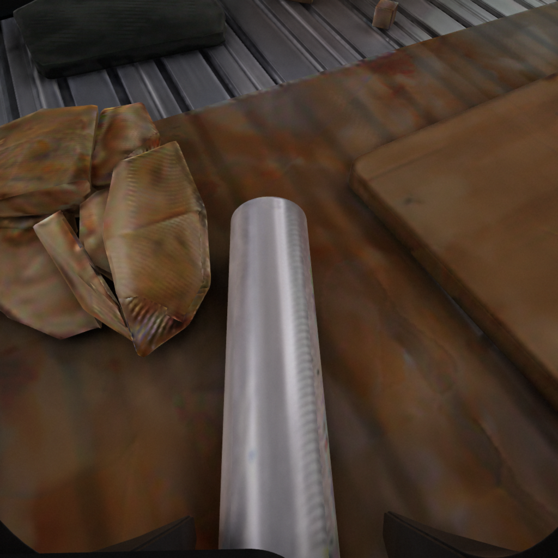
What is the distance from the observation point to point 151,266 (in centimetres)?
17.6

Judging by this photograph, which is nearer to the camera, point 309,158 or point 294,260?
point 294,260

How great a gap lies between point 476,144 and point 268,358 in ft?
0.677

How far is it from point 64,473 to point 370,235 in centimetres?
19.5

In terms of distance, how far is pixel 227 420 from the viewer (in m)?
0.148

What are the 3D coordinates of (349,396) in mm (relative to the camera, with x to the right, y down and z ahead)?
(33, 56, 185)

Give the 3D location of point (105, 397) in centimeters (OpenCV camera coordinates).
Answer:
(-8.1, 5.6, 18.4)

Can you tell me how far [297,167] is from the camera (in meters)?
0.266

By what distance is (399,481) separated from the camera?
167 millimetres

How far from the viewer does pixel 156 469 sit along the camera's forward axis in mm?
168

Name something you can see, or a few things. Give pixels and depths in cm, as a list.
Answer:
- small brown block [384, 9]: 35.1 cm
- shiny silver roll [280, 401]: 14.2 cm

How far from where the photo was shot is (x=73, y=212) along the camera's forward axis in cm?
21.6

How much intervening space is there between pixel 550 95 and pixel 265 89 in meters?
0.210

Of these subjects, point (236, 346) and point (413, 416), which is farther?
point (413, 416)

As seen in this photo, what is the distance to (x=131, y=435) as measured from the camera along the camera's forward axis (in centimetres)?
17.5

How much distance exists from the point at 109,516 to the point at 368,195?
8.20 inches

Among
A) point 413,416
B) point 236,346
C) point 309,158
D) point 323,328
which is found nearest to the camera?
point 236,346

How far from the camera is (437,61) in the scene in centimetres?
33.6
